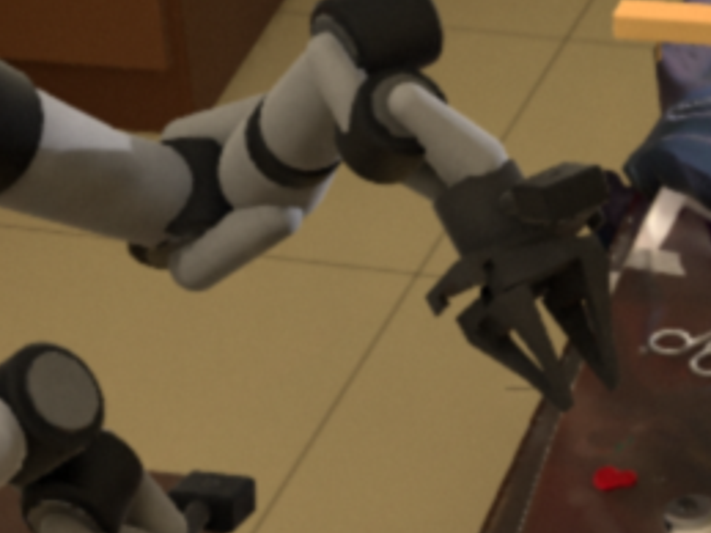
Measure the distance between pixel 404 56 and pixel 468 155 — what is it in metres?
0.07

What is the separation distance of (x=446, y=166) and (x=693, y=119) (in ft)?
1.31

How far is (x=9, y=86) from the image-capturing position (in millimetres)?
2572

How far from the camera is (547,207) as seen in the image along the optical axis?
2.40 metres

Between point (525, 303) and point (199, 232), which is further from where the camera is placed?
point (199, 232)

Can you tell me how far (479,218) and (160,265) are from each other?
0.35m

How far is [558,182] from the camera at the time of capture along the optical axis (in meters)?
2.40

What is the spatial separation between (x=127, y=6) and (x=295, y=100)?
1.84 meters

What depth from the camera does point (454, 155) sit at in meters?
2.47

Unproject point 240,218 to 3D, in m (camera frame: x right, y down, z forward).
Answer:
(-0.074, -0.031, 2.700)

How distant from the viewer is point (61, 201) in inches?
104.12

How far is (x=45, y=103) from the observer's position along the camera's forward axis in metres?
2.62

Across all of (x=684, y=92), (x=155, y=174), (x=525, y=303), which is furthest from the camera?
(x=684, y=92)

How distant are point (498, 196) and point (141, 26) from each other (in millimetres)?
1975

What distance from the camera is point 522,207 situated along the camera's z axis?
95.26 inches

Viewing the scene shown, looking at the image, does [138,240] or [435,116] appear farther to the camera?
[138,240]

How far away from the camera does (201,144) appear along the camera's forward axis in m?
2.73

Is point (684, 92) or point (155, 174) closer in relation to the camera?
point (155, 174)

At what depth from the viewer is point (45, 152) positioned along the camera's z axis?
260.9 centimetres

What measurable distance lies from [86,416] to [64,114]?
1.268ft

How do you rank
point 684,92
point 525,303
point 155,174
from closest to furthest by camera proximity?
point 525,303, point 155,174, point 684,92

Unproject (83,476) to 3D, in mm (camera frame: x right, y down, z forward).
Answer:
(-149, 115, 2315)

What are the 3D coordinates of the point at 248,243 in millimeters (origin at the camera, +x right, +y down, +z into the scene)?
(-68, -15, 2700)
